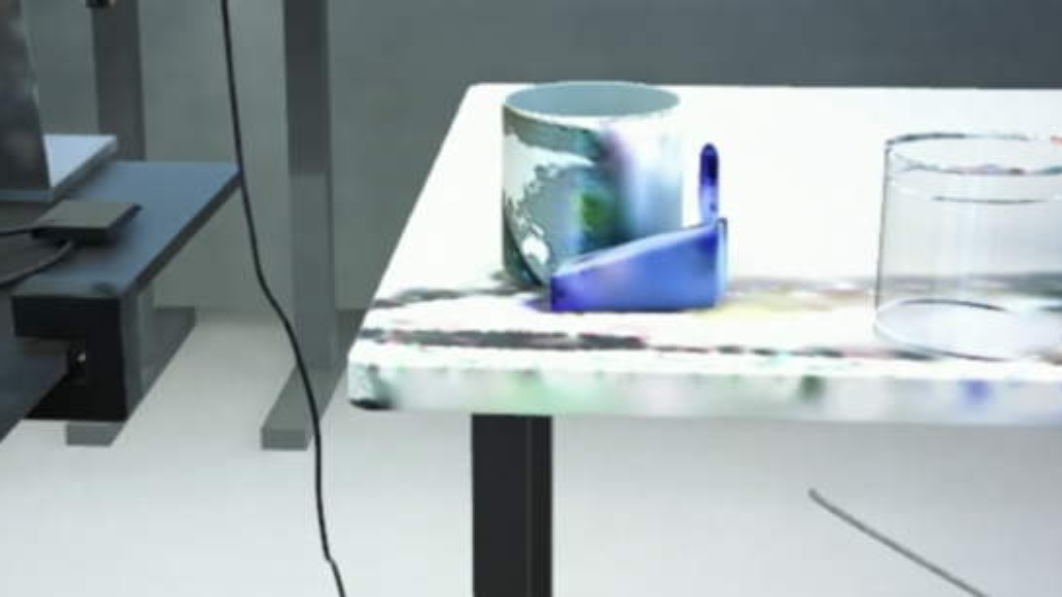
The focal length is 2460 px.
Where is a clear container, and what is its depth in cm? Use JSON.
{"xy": [998, 236], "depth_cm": 129.6}
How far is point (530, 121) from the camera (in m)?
1.424
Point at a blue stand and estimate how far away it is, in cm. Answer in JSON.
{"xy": [652, 282], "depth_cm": 139.7}
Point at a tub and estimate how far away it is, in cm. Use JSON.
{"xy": [621, 135], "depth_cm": 141.2}
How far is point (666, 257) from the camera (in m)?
1.392
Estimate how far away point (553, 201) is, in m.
1.430
